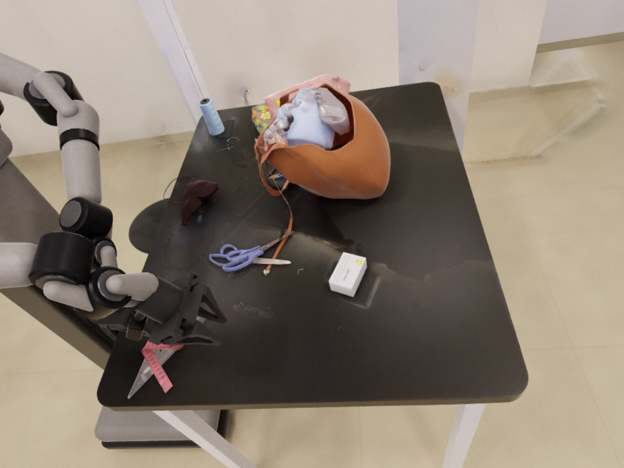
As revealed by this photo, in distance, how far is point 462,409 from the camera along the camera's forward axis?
87.0 cm

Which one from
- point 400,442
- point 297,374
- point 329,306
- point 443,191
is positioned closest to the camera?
point 297,374

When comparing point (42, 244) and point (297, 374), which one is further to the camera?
point (297, 374)

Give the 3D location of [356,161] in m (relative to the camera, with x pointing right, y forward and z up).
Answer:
(0.093, 0.867, 0.150)

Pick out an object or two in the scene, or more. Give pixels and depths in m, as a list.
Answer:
- periwinkle blue handled scissors (253, 251): 0.975 m
- pink measuring tape (156, 366): 0.841 m
- light blue thread spool (209, 113): 1.295 m
- brown leather tote bag (347, 163): 0.857 m

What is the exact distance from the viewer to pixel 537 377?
1580 millimetres

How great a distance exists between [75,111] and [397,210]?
699 mm

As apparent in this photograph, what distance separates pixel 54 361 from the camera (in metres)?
2.009

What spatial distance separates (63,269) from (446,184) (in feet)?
2.772

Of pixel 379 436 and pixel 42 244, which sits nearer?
pixel 42 244

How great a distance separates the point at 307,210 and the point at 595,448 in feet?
4.206

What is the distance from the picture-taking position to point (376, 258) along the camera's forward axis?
0.925 m

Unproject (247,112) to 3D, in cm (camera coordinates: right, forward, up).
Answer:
(-21.8, 141.8, 41.2)

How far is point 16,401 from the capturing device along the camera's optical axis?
190.2cm

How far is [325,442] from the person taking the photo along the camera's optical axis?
1562 mm

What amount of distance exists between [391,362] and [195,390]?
1.227ft

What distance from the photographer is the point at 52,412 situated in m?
1.834

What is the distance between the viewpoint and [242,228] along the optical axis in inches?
41.72
